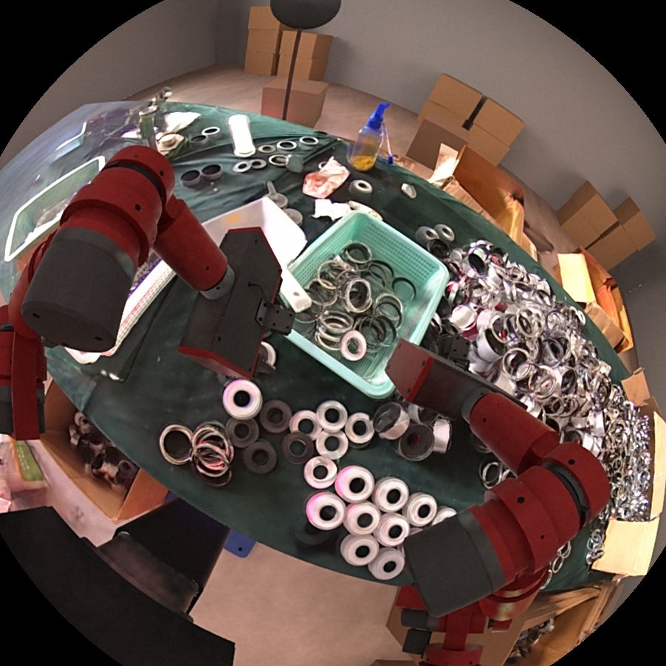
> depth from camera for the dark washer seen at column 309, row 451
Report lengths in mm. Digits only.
434
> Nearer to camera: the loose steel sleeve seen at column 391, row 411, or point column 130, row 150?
point column 130, row 150
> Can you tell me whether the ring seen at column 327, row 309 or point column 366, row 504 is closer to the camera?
point column 366, row 504
